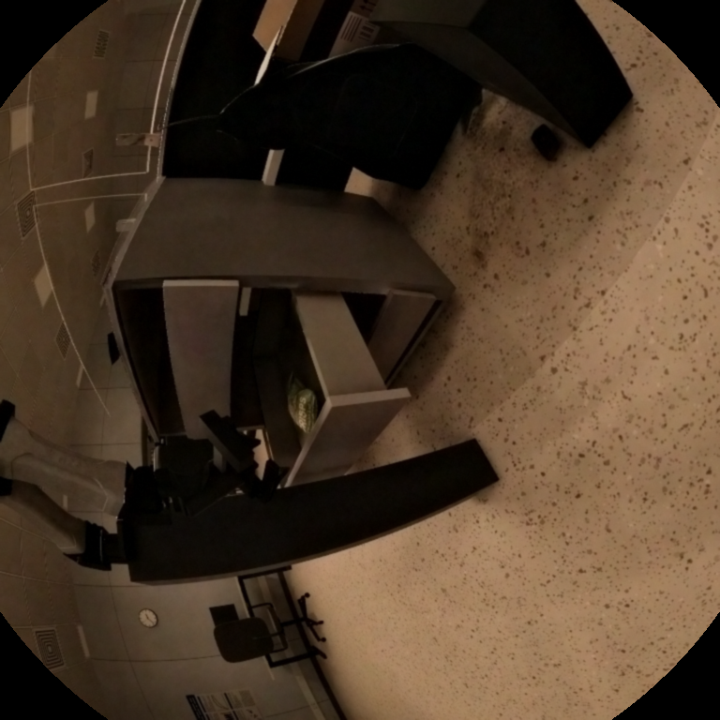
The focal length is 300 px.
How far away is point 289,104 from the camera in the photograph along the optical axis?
0.562 metres

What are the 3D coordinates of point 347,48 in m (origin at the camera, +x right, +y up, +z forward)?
(-0.036, 0.893, 0.536)

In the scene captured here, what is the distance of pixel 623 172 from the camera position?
36.4cm

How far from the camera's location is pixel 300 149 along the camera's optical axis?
876 mm

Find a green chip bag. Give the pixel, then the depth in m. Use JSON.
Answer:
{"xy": [302, 406], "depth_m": 0.725}

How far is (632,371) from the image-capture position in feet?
1.380

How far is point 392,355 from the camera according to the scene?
873 millimetres

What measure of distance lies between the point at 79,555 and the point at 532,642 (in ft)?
3.771

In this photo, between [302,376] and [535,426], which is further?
[302,376]

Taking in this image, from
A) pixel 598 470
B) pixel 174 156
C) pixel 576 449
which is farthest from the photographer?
pixel 174 156

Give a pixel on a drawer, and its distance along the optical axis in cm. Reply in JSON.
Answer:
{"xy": [192, 349], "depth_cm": 57.5}

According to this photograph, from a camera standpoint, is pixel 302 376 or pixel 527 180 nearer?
pixel 527 180

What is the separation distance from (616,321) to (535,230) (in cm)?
28.8

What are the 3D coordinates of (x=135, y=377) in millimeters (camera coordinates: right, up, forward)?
(-528, -41, 575)

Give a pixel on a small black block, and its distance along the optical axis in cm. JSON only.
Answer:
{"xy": [546, 137], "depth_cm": 47.9}

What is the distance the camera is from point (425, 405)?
98.8cm

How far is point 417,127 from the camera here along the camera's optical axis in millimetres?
717

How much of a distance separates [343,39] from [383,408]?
989 mm

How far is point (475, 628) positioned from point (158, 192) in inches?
68.80

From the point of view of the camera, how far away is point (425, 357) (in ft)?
3.215
